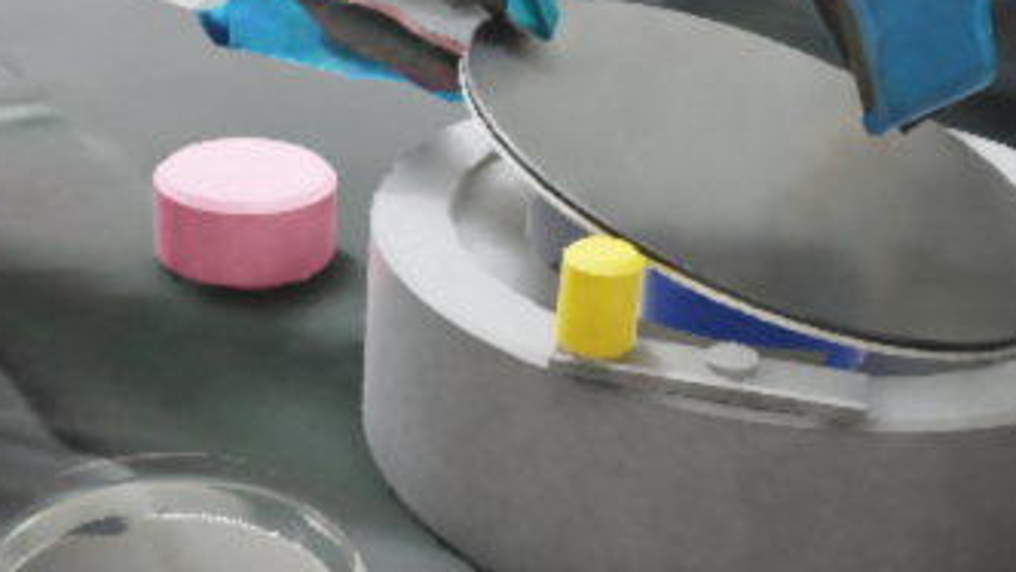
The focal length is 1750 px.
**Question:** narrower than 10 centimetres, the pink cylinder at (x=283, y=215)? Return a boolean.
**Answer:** true

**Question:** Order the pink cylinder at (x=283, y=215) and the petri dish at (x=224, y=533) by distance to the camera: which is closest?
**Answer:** the petri dish

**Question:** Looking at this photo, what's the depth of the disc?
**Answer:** around 44.4 centimetres

